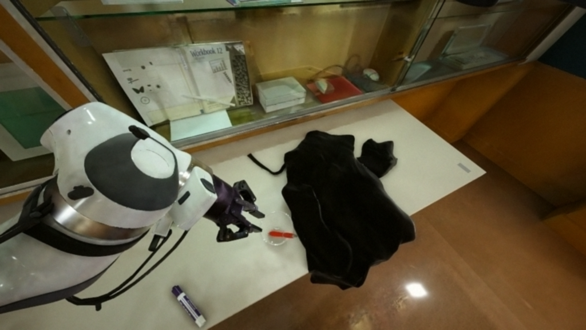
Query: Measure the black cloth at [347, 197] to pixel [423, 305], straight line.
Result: About 1075 millimeters apart.
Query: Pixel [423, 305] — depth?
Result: 1130 millimeters, roughly.
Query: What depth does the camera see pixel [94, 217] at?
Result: Looks like 160 millimeters.
